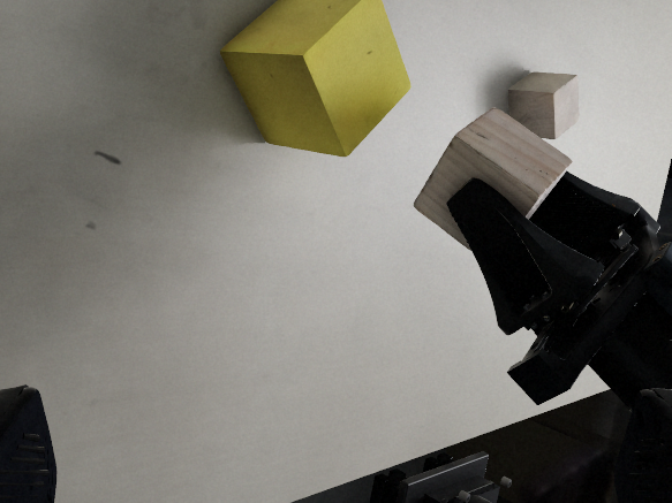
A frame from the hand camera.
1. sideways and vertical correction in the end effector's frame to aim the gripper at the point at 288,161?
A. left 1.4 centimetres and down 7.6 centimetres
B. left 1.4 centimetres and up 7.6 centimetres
A
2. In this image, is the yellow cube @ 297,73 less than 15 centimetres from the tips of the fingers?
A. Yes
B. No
B
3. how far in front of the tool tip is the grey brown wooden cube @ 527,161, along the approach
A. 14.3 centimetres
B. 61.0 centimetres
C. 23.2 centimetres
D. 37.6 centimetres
C
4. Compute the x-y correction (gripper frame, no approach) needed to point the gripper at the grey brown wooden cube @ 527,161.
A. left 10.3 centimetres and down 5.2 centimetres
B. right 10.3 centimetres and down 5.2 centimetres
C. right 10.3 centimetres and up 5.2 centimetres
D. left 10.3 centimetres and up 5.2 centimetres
B
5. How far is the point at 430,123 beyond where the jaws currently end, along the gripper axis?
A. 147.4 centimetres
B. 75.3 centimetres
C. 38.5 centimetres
C
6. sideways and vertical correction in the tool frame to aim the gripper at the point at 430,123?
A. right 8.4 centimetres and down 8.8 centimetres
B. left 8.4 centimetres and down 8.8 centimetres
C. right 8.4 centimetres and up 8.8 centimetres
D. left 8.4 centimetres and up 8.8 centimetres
A
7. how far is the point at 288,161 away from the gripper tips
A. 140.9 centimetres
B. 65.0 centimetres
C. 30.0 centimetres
C
